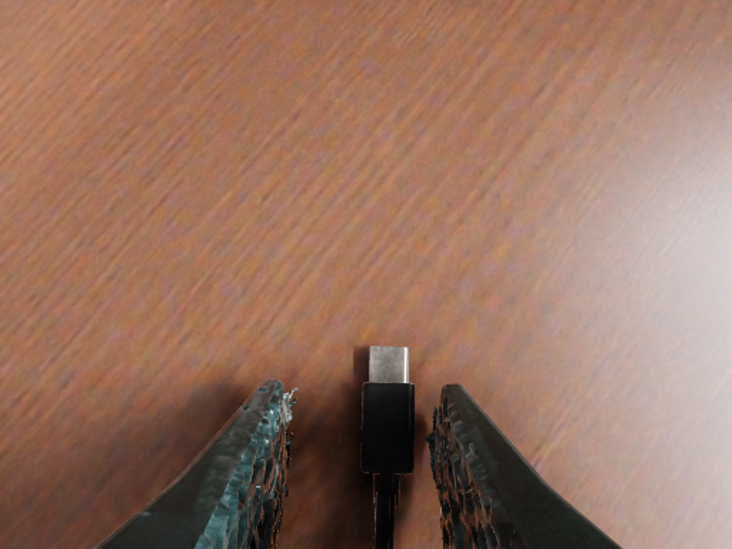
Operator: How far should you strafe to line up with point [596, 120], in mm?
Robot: right 56 millimeters
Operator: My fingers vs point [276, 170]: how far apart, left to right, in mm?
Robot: left 20 millimeters
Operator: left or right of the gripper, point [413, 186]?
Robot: right
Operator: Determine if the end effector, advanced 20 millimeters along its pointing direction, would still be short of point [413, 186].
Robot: yep
